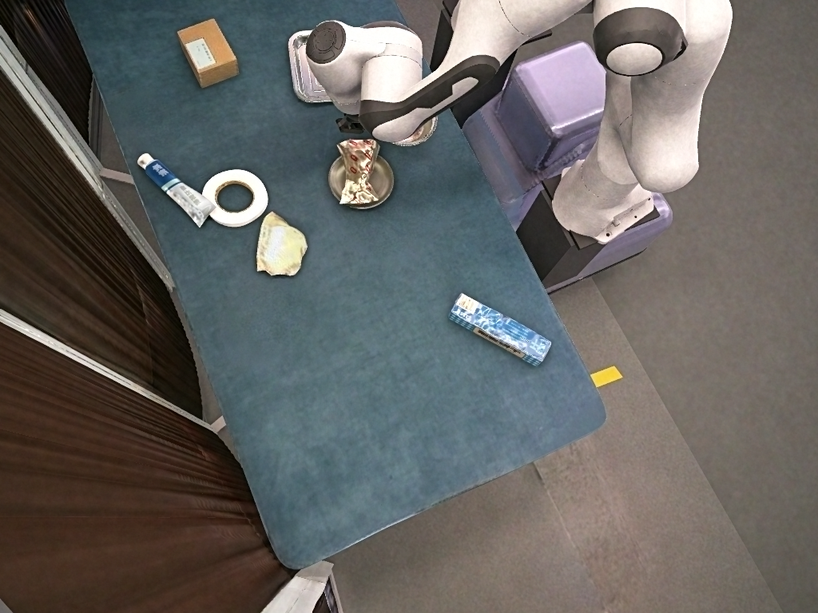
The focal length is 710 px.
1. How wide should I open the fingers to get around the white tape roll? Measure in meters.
0.10 m
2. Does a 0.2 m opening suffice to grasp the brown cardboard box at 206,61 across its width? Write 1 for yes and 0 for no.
1
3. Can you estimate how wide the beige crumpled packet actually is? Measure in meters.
0.09 m
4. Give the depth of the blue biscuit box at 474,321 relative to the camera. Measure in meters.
1.37 m
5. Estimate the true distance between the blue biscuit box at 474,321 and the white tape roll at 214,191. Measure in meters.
0.59 m
